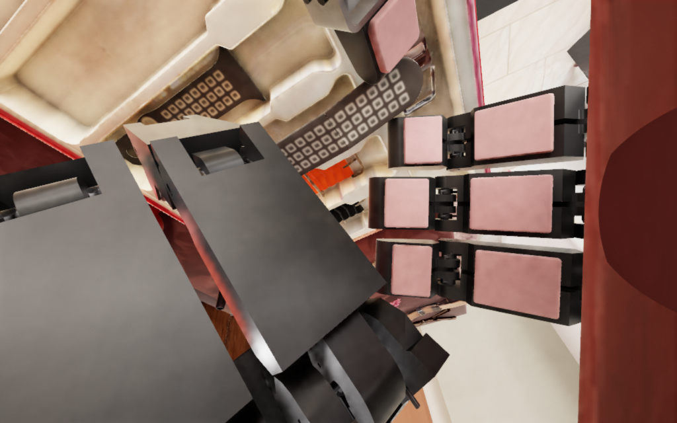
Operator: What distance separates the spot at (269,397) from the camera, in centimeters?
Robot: 6.7 cm or so.
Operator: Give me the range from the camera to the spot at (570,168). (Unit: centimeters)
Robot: Estimated at 151.1 cm.
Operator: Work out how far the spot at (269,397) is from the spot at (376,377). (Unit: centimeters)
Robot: I'd say 3.7 cm.
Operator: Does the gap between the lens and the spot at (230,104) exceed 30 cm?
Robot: no
